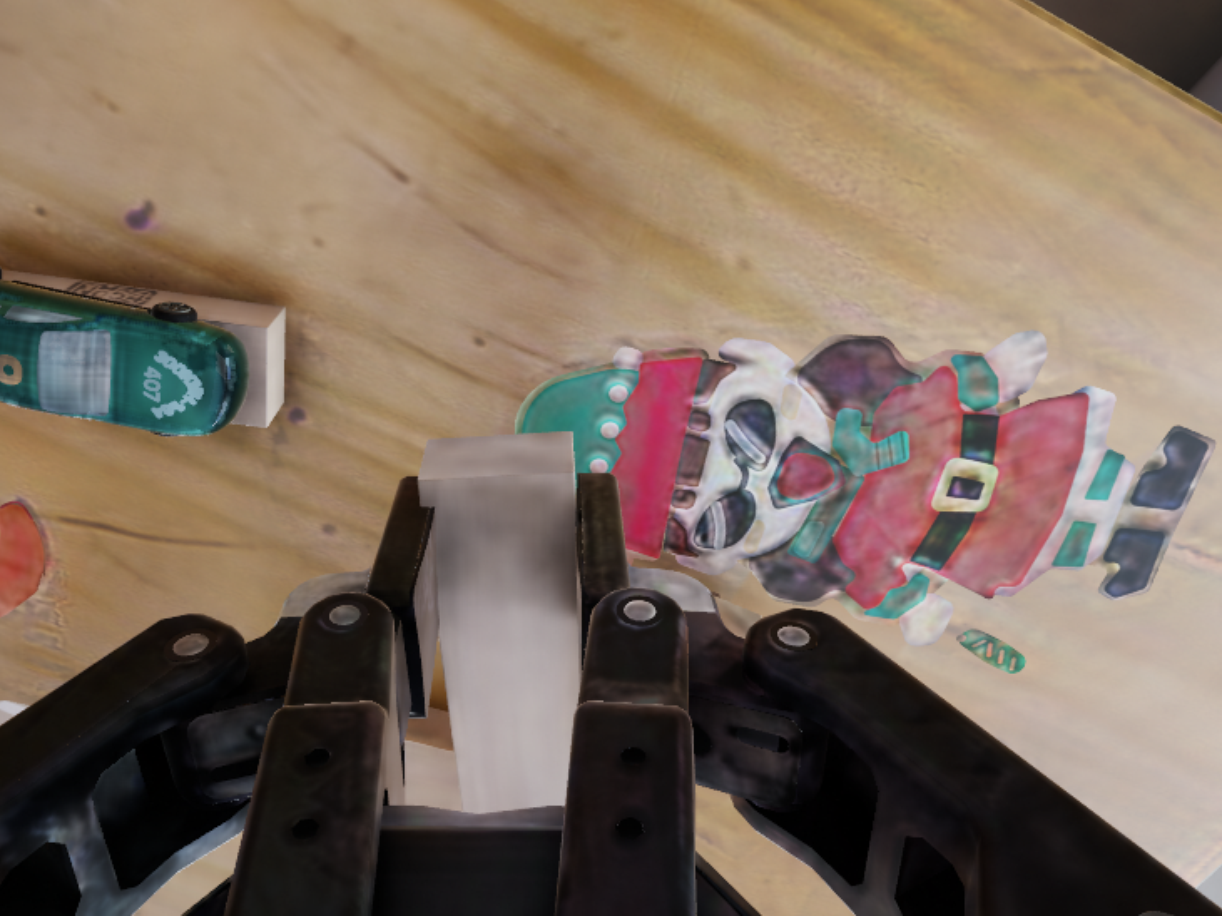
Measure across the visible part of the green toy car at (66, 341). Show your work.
Physical size ≈ 2.6 cm
Endpoints: (51, 414), (77, 294)
Apparent size = √((77 − 51)² + (414 − 294)²) = 123 px
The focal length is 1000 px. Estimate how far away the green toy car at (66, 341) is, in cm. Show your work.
Distance from the camera = focal length × physical size ÷ apparent size = 1000 × 2.6 ÷ 123 = 21.1 cm
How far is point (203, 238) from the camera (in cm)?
22.4
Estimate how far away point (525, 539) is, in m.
0.159
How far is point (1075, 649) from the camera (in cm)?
26.7
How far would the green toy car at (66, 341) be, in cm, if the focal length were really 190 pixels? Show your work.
Distance from the camera = focal length × physical size ÷ apparent size = 190 × 2.6 ÷ 123 = 4.0 cm
